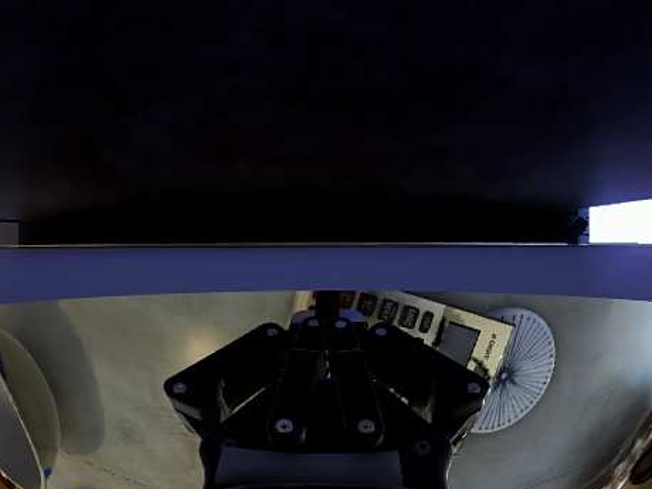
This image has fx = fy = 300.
the metal bowl at [9, 369] depth (from camera) (centimetres) = 14.0
estimated 3D distance, the metal bowl at [9, 369] to the surface at [588, 91] (centimetres) = 51.7
front-most of the surface at [165, 355], the surface at [247, 461] = surface at [247, 461]
the surface at [70, 376] camera distance (centimetres) = 20.1
camera-to-surface at [588, 91] distance (centimetres) = 15.0
3D distance between the surface at [547, 332] and the surface at [247, 461] (centimetres) = 22.5
the surface at [257, 135] vs the surface at [547, 332] depth delta (centimetres) = 12.5
distance camera to the surface at [271, 40] (centimetres) = 14.7
